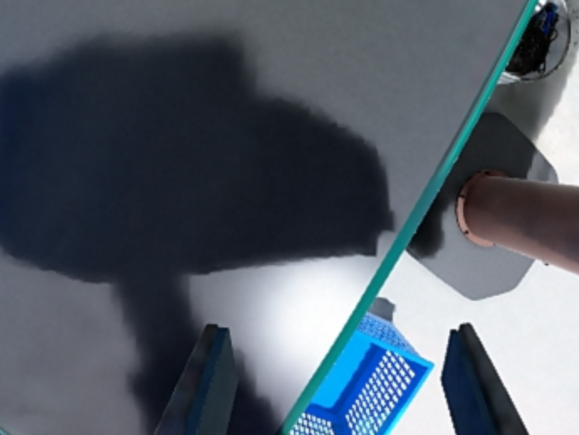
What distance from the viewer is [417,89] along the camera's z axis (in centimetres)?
17.1

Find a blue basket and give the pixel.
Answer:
(361, 361)

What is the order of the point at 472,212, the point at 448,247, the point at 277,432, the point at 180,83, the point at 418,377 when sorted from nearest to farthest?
the point at 180,83
the point at 277,432
the point at 418,377
the point at 472,212
the point at 448,247

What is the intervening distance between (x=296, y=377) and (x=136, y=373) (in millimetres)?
73

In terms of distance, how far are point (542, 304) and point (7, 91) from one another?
1.402 m

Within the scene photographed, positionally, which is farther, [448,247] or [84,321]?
[448,247]

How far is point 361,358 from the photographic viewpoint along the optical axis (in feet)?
3.692

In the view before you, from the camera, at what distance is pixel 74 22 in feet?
0.510

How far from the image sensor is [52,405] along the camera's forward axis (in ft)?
0.577

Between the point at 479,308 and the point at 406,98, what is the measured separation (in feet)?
3.735

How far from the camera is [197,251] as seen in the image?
0.172 m

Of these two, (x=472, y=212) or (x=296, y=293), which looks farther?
(x=472, y=212)

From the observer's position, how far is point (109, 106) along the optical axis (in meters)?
0.162

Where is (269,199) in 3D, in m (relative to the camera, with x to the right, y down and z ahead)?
(-0.008, -0.007, 0.172)

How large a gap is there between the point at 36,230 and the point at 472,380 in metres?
0.175

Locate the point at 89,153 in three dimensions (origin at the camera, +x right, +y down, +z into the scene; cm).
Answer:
(-8.3, -2.7, 16.4)

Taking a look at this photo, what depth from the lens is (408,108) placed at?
172mm

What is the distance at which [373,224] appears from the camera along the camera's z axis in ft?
0.580
